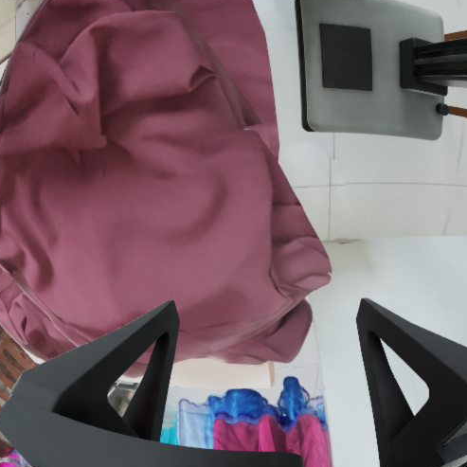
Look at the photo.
left/right + up/down from the tool axis to the maroon fabric garment at (146, 207)
I need it in centimeters. Write numbers in words.
Answer: left: eight centimetres, up: two centimetres
how far is pixel (26, 315) off the gripper centerline, left or right? I need it in centimeters. Write numbers in words.
Answer: left: thirty-nine centimetres
To aim at pixel (112, 30), where should the TCP go, across and up or down? I need it in centimeters. Write numbers in words.
Answer: left: ten centimetres, up: fifteen centimetres
How far in front of the end effector tip, along its axis, is pixel (112, 30)? I need it in centimeters. Write numbers in words.
Answer: seven centimetres
